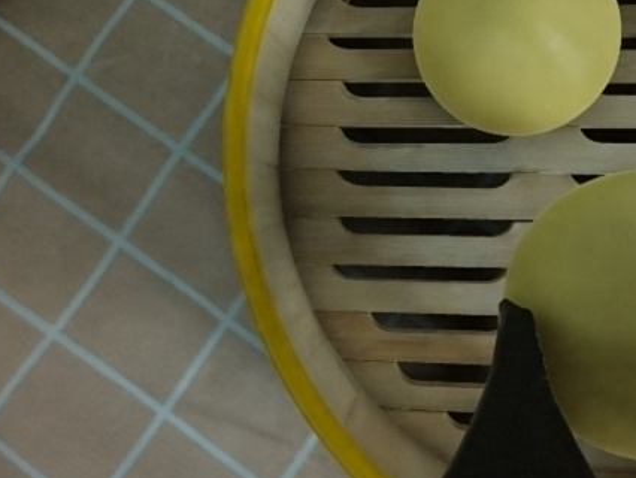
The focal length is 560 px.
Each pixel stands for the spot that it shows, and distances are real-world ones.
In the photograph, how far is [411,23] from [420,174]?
0.169 feet

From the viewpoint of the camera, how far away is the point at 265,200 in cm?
15.8

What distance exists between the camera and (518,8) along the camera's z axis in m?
0.119

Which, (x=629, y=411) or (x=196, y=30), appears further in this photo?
(x=196, y=30)

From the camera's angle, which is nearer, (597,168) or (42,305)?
(597,168)

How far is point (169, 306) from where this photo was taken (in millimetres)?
213

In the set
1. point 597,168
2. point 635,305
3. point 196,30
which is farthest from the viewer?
point 196,30

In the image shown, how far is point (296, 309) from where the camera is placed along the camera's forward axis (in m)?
0.160

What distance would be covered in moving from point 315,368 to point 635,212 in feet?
0.293

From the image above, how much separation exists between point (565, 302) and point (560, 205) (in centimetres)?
2.0

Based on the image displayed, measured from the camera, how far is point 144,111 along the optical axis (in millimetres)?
206

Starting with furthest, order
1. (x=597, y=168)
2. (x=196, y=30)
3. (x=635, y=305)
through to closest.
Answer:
(x=196, y=30) → (x=597, y=168) → (x=635, y=305)

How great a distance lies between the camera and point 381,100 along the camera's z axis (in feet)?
0.545

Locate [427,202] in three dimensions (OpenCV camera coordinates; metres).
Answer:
(0.033, -0.011, 0.165)

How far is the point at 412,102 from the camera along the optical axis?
16.4cm

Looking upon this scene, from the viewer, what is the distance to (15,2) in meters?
0.215

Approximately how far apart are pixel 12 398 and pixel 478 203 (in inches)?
6.76

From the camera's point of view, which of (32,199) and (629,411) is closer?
(629,411)

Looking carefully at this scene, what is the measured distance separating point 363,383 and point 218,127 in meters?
0.100

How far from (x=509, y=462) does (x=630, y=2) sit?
173 mm

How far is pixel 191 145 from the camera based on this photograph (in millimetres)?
205

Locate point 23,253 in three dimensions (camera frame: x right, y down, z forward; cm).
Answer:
(-10.4, 0.3, 22.0)

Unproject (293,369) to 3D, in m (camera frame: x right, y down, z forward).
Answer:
(-0.005, 0.029, 0.136)
